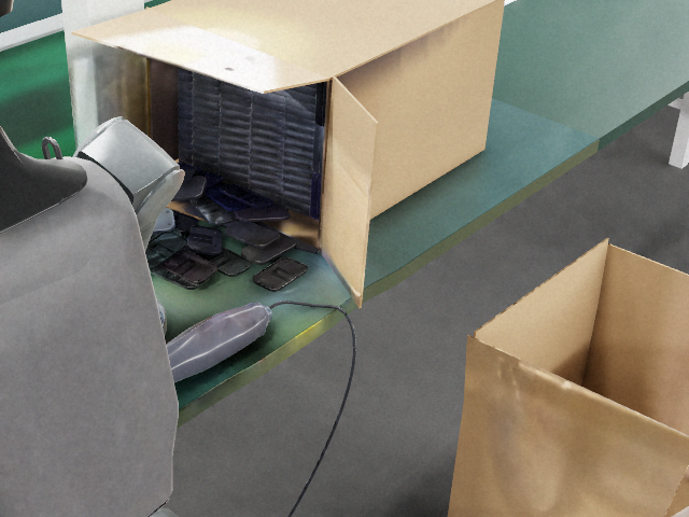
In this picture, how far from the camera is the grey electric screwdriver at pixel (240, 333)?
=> Judging by eye, the grey electric screwdriver at pixel (240, 333) is 137 cm from the camera.
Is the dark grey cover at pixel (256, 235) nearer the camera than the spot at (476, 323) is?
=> Yes.
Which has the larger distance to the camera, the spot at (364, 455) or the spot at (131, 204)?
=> Comparing the spot at (131, 204) and the spot at (364, 455), the more distant object is the spot at (364, 455).
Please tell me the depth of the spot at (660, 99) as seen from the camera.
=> Judging by eye, the spot at (660, 99) is 202 cm from the camera.
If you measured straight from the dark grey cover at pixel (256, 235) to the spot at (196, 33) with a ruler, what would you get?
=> Taking depth into account, the dark grey cover at pixel (256, 235) and the spot at (196, 33) are 25 cm apart.
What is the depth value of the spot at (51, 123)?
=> Relative to the camera, the spot at (51, 123) sits at a depth of 183 cm.
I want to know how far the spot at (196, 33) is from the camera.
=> Seen from the camera, the spot at (196, 33) lies at a depth of 153 cm.
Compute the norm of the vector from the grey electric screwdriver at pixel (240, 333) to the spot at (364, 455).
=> The actual distance between the grey electric screwdriver at pixel (240, 333) and the spot at (364, 455) is close to 106 cm.
